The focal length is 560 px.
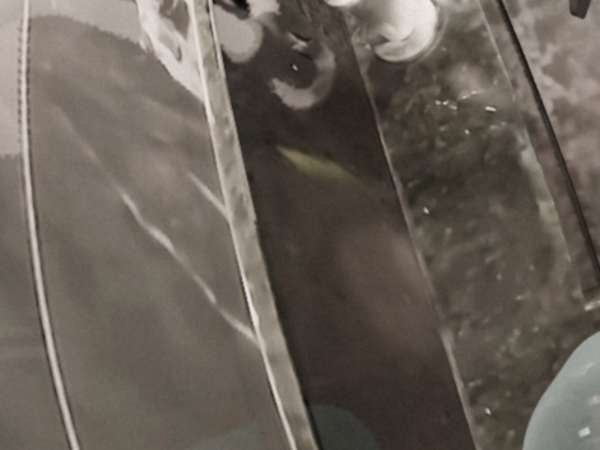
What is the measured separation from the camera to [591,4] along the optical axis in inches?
14.52

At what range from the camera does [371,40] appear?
353mm

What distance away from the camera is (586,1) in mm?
193

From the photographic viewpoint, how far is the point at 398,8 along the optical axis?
315 mm

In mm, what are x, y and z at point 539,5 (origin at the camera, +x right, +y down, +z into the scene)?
(188, -177, 394)

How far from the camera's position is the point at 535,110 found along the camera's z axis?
14.14 inches

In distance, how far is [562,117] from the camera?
0.384m

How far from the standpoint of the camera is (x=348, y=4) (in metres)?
0.285

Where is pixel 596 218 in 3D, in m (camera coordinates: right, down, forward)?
(0.216, -0.003, 0.368)

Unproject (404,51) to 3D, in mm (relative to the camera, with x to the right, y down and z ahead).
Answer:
(64, -110, 338)

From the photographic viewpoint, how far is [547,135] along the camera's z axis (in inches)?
14.38

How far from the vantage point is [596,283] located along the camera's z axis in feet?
1.123
